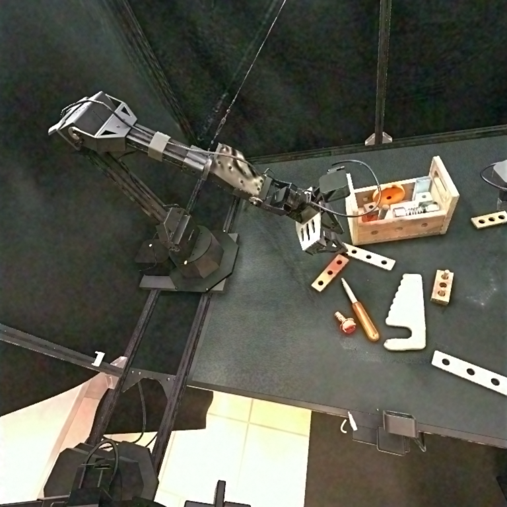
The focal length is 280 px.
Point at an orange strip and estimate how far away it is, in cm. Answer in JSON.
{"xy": [323, 278], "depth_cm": 67.8}
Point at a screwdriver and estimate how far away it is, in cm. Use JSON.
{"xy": [363, 315], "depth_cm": 58.7}
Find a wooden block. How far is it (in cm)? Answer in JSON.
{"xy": [439, 280], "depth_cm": 58.3}
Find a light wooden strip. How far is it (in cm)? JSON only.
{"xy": [359, 255], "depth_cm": 68.4}
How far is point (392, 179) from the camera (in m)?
0.793
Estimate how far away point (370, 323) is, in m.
0.575
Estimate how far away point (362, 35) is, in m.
0.661
